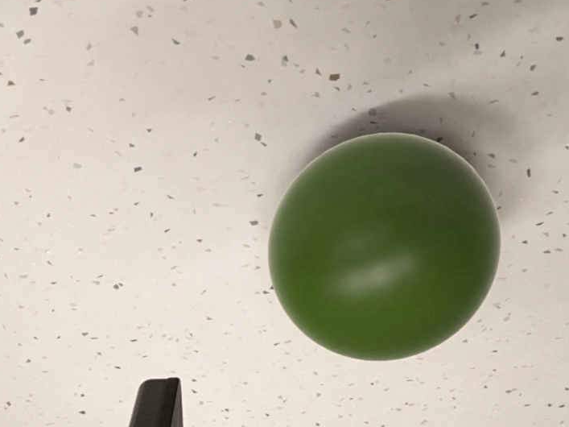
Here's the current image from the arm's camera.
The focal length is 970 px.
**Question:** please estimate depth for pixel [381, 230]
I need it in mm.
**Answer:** About 231 mm.

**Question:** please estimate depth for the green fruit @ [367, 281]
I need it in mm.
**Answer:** About 233 mm.

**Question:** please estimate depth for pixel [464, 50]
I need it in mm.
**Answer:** About 248 mm.

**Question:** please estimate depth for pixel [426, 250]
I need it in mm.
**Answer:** About 231 mm.

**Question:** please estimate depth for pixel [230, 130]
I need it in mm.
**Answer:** About 266 mm.

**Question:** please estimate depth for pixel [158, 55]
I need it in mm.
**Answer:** About 246 mm.

